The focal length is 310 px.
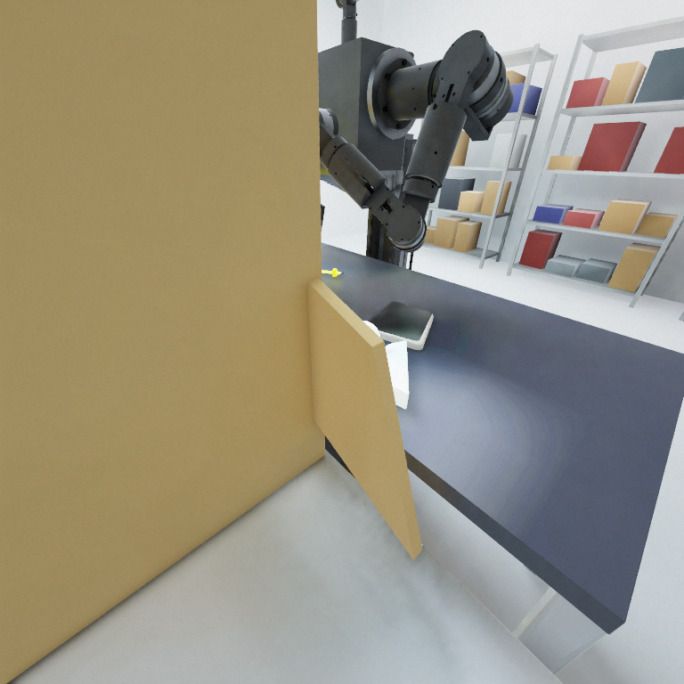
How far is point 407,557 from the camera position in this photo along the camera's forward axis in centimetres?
35.6

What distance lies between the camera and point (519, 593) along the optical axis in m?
0.842

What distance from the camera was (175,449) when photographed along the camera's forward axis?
0.288 metres

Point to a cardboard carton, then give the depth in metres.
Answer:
(360, 358), 0.276 metres

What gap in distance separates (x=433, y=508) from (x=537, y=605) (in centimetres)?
80.6

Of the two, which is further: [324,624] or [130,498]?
[324,624]

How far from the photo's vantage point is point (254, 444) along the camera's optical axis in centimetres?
35.9

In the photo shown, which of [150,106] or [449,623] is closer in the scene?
[150,106]

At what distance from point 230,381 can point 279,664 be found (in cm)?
26.2

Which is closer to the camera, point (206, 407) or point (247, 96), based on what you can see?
point (247, 96)

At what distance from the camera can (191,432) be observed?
29.3 cm

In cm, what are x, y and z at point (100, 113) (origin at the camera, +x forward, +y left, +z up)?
(17.0, 13.4, 12.7)

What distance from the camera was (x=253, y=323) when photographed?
292 mm

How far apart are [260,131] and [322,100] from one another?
725 mm

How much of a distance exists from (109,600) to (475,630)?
364 mm

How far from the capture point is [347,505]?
0.409m

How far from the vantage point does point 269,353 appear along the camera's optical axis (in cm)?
32.0

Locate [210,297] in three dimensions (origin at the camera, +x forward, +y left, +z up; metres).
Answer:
(0.254, 0.109, 0.036)
